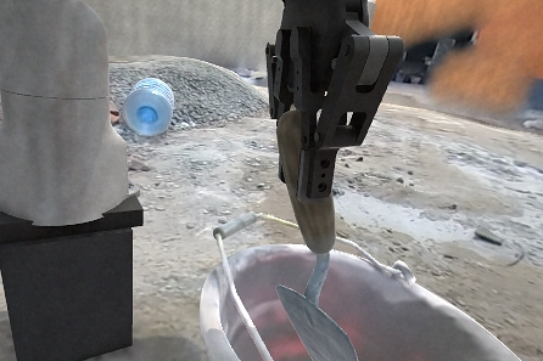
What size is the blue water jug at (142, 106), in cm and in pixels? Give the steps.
Actual size ≈ 26.8 cm
Edge pixels: (123, 106), (174, 106)
Size in the image = 174 - 123 = 51 px
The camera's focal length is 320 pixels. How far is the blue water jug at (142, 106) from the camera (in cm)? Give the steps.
Depth = focal length * actual size / size in the image = 320 * 26.8 / 51 = 168.2 cm
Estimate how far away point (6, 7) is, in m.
0.292
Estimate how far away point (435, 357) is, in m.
0.356
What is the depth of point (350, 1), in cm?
15.7
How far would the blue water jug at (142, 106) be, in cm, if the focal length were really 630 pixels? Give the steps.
Depth = focal length * actual size / size in the image = 630 * 26.8 / 51 = 331.1 cm
